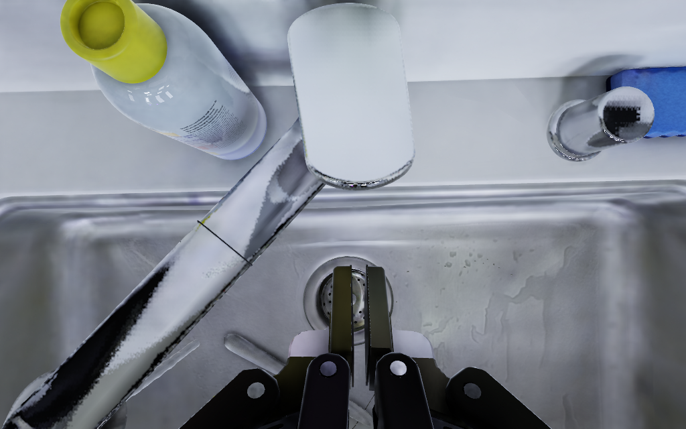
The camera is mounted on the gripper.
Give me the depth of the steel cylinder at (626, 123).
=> 0.293 meters, roughly.
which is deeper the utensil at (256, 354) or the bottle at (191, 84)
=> I think the utensil.
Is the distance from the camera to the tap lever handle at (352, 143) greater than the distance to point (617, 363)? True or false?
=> false
